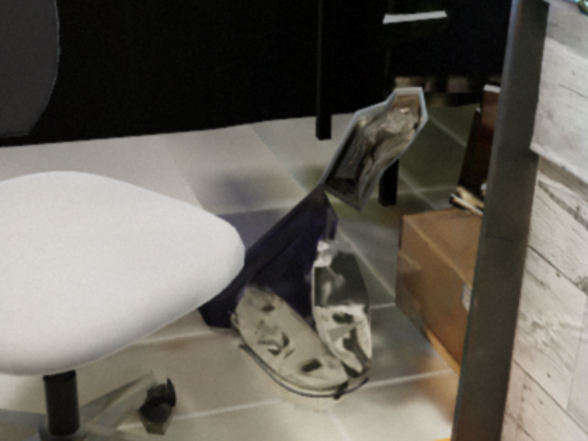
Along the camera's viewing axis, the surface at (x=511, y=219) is 0.93 m out.
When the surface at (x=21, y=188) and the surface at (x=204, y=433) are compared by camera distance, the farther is the surface at (x=204, y=433).
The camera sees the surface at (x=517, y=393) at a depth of 0.99 m.
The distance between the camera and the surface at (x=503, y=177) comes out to 0.91 m.
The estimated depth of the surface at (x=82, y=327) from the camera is 1.42 m.
